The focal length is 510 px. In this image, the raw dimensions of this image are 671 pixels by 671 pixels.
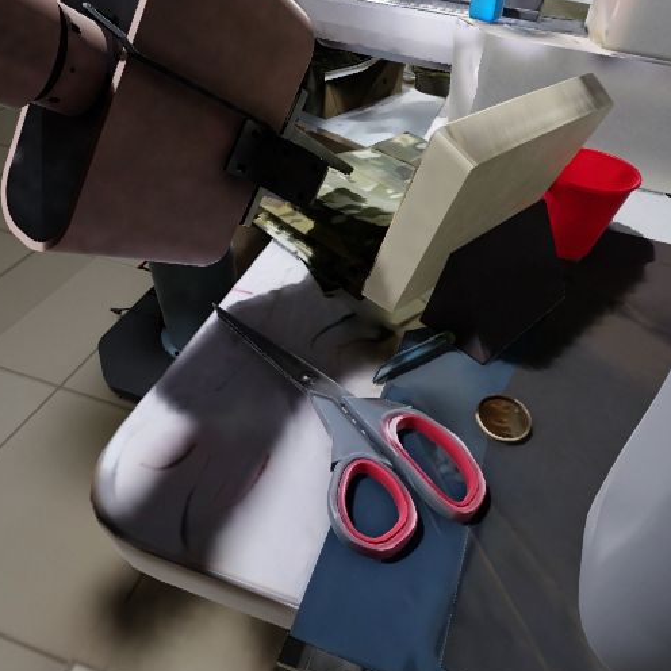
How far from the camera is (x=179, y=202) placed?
24.7cm

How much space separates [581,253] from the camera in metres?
0.410

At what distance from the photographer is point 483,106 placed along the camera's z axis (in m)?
0.506

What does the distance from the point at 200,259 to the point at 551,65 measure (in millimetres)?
389

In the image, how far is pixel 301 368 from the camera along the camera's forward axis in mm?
311

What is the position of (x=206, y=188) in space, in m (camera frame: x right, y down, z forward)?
(-0.063, -0.073, 0.255)

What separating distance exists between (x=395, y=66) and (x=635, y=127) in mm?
924

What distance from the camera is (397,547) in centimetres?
23.2

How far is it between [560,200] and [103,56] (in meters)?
0.318

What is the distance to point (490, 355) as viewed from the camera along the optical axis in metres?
0.326

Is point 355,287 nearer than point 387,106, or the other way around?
point 355,287

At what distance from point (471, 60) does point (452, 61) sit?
0.135 feet

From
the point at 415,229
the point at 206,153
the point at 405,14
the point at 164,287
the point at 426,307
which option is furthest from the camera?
the point at 164,287

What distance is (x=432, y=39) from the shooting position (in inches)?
20.85

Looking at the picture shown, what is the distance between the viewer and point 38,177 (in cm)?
22.1

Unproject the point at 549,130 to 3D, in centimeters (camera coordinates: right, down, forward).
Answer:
(11.5, -11.0, 26.3)

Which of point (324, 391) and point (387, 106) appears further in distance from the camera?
point (387, 106)
